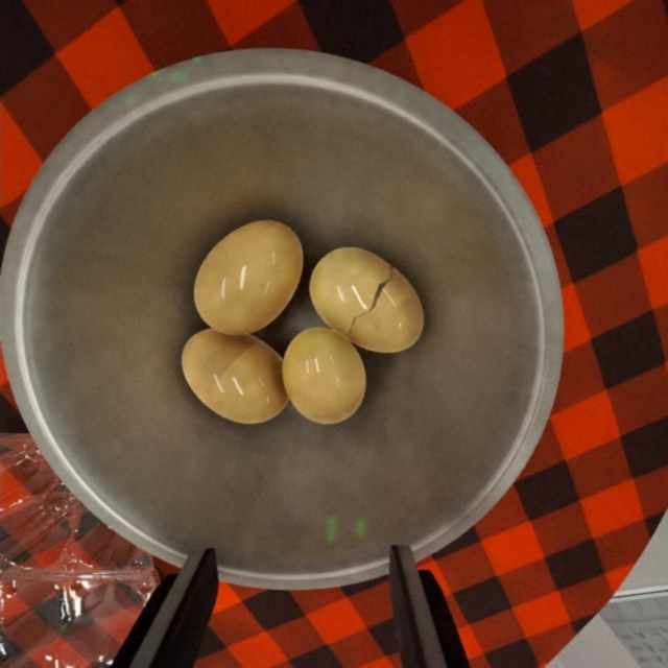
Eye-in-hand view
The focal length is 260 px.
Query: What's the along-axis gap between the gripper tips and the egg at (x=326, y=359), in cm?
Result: 3.1 cm forward.
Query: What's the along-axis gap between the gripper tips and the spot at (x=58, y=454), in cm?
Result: 0.9 cm forward.
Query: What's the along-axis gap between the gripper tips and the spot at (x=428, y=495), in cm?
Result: 2.3 cm forward.
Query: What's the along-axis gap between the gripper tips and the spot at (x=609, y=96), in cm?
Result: 8.0 cm forward.
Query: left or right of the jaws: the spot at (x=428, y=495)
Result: Going by the photo, right.
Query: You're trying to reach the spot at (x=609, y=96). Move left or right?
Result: Right, I think.
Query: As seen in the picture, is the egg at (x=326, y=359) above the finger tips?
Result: Yes.
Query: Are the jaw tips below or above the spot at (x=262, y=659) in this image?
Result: The jaw tips appear above the spot at (x=262, y=659) in the image.
